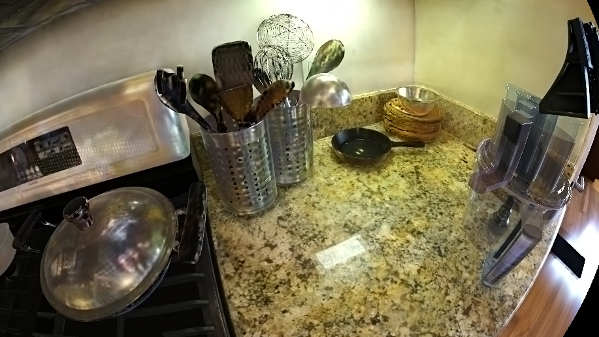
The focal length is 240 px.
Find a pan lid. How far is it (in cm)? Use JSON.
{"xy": [78, 273], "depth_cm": 19.6}
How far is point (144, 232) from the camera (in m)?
0.27
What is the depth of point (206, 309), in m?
0.26
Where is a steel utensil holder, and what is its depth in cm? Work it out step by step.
Location: (255, 198)
Endpoints: (210, 165), (272, 157)
Size in the image = √((272 - 210)² + (165 - 157)²) = 63 px
Physical size ≈ 11.2 cm
Distance = focal length · physical size / size in the image = 240 · 11.2 / 63 = 42.7 cm
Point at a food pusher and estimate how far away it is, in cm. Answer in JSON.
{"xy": [528, 110], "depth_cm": 16.4}
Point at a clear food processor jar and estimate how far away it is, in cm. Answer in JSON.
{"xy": [502, 226], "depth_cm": 22.4}
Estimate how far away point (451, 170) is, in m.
0.47
